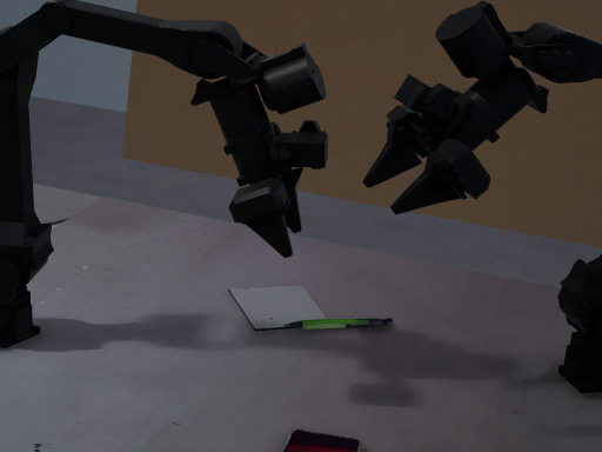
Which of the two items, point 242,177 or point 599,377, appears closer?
point 242,177

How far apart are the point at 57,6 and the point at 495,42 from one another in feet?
1.623

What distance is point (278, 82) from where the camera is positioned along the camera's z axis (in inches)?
49.96

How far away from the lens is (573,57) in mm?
1217

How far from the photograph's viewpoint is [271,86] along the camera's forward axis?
127.1cm

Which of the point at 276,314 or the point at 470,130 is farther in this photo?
the point at 276,314

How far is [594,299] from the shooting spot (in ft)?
4.460

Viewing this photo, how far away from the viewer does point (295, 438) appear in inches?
49.29

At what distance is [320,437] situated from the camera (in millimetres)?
1258

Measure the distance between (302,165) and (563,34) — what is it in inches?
12.84

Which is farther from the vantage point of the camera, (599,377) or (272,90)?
(599,377)

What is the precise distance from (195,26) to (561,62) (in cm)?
40.9

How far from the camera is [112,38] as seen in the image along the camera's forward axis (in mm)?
1284

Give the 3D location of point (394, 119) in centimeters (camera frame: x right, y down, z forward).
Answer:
(10.9, -12.4, 130.2)

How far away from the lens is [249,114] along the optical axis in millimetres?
1289

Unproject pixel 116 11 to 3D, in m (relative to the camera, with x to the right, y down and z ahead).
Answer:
(-0.213, -0.249, 1.300)

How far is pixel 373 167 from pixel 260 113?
0.145 m

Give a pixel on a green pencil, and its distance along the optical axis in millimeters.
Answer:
(318, 323), 1529 millimeters
